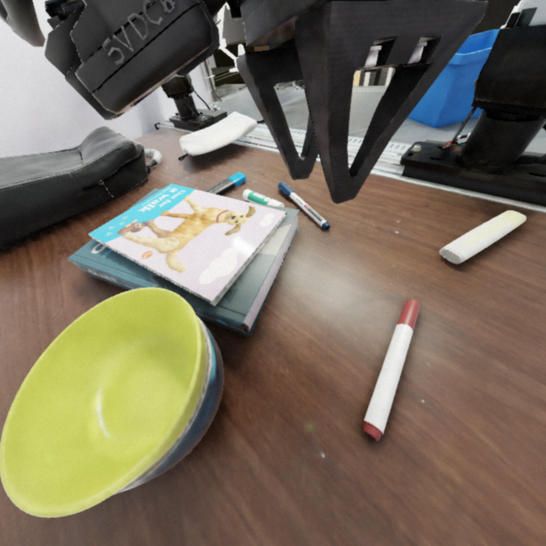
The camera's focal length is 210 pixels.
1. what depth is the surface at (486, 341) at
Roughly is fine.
19 cm
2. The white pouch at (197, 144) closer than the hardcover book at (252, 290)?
no
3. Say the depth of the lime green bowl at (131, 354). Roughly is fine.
17 cm
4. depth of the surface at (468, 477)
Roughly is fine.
15 cm
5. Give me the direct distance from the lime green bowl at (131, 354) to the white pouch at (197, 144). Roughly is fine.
46 cm
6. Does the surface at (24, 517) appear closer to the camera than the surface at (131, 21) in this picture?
no
